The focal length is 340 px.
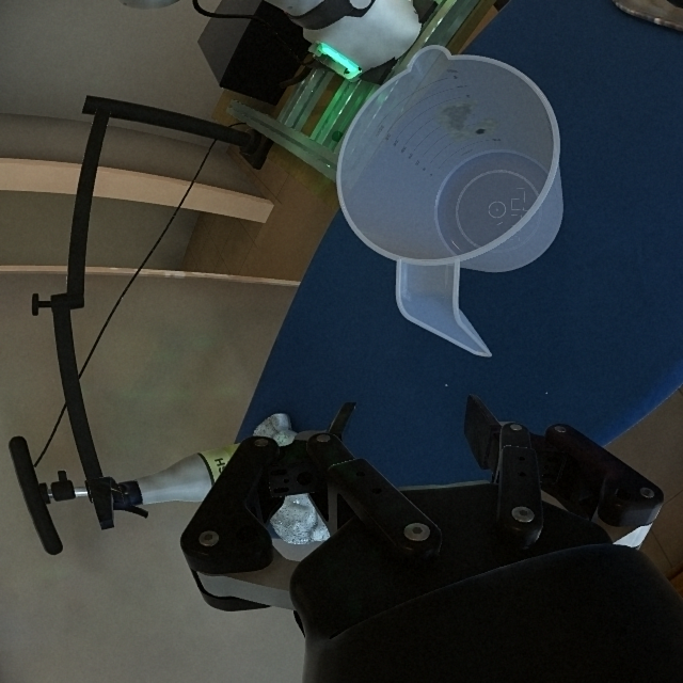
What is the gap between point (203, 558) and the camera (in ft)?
0.206

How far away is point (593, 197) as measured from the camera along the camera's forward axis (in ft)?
0.609

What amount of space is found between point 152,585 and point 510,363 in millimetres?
593

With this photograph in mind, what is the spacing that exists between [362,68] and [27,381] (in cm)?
82.5

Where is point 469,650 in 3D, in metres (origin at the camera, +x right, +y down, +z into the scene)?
(0.014, 0.035, 0.025)

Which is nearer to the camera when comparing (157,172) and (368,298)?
(368,298)

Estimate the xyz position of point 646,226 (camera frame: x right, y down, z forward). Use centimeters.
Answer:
(21.5, -8.1, 16.1)

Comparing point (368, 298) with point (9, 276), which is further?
point (9, 276)

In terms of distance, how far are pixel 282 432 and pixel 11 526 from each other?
0.501 metres

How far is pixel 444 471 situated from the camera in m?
0.281

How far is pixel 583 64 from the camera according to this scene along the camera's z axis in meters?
0.167

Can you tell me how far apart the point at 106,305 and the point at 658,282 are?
39.80 inches

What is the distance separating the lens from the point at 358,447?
0.350 m

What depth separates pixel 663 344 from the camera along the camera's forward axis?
6.21 inches

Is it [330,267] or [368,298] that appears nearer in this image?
[368,298]

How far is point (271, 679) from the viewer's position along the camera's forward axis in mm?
352

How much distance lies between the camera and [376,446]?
1.093ft

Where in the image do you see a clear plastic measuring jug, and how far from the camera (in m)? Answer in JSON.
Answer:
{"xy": [419, 160], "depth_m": 0.234}
